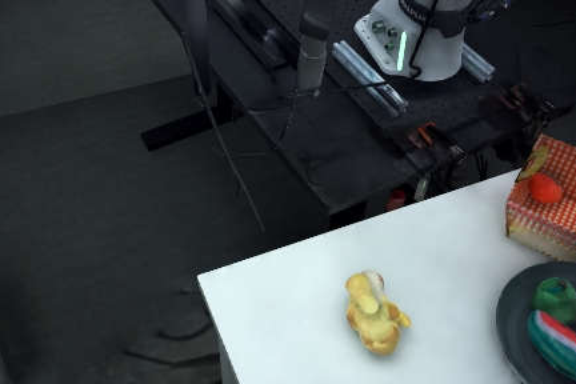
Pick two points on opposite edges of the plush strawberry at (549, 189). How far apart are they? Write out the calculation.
Physical span ≈ 6.3 cm
Endpoints: (529, 180), (561, 195)
Span in pixels = sqrt((561 - 529)^2 + (195 - 180)^2) = 35 px
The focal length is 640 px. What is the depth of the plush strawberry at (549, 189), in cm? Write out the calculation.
Distance = focal length * physical span / span in pixels = 640 * 6.3 / 35 = 115.2 cm
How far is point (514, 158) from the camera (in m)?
1.253
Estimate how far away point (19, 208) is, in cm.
203.7
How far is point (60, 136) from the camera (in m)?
2.241
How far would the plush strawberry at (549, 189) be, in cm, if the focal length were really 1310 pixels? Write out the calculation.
Distance = focal length * physical span / span in pixels = 1310 * 6.3 / 35 = 235.8 cm
